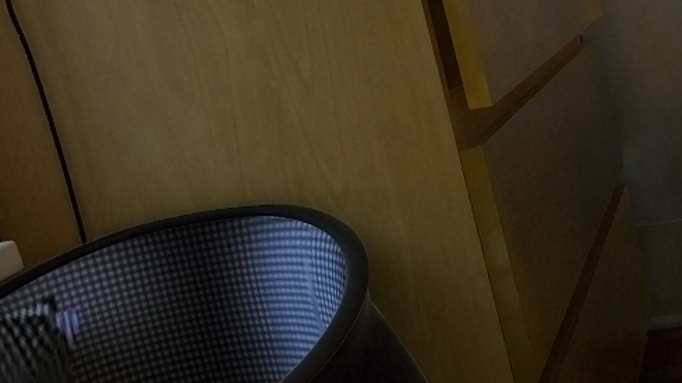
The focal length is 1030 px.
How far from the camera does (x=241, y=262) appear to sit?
0.882 m

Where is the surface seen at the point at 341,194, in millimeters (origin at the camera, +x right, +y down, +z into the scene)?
(0, 2, 858)

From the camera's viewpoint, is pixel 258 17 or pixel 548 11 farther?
pixel 548 11

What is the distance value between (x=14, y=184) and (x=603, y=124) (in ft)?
2.693

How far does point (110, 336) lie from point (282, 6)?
32.6cm

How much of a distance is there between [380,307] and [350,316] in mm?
217

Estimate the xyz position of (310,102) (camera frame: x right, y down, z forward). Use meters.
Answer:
(-0.025, -0.073, 0.847)

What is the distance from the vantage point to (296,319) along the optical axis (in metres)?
0.855

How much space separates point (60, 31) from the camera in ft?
2.988

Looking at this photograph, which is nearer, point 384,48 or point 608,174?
point 384,48

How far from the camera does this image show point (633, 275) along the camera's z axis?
147.2 cm

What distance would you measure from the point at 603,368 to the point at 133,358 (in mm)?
517

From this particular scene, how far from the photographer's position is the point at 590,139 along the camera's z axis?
130.8cm

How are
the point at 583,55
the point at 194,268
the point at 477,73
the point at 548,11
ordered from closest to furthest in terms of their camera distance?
the point at 477,73 < the point at 194,268 < the point at 548,11 < the point at 583,55

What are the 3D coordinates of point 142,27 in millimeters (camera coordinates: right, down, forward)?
(-167, -139, 882)

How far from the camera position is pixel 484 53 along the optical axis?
31.58 inches

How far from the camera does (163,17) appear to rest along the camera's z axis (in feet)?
2.864

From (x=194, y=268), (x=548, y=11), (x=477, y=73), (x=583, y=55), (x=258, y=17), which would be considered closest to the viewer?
(x=477, y=73)

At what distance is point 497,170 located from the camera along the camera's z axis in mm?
838

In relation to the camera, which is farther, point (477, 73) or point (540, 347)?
point (540, 347)

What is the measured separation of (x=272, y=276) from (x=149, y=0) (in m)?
0.253

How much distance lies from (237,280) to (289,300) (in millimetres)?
57

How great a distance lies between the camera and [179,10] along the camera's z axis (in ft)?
2.843
